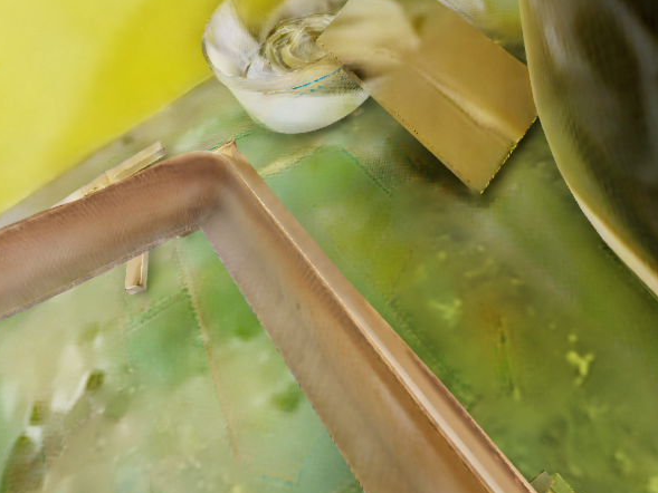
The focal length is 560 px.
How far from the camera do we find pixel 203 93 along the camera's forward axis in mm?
291

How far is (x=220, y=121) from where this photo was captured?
0.272 m

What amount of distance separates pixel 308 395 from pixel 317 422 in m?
0.055

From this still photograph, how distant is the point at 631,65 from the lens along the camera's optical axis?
0.373 ft

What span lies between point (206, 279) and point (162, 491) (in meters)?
0.077

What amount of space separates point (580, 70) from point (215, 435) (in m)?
0.144

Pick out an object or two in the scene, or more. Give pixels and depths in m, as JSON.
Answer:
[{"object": "tan rectangular offcut", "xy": [428, 80], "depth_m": 0.210}]

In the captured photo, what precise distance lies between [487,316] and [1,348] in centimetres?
18.9

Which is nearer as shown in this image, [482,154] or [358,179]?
[482,154]

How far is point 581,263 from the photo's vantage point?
0.569 ft

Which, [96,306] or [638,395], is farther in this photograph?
[96,306]

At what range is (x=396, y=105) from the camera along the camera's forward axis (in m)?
0.204

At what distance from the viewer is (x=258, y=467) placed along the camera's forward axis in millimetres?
164

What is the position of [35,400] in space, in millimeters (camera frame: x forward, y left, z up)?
(202, 108, -57)

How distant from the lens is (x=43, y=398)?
0.202 metres

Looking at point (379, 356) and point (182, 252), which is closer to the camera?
point (379, 356)

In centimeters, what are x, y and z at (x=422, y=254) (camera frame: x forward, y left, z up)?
(19.2, -3.2, -0.3)

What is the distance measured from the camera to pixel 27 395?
20.5 centimetres
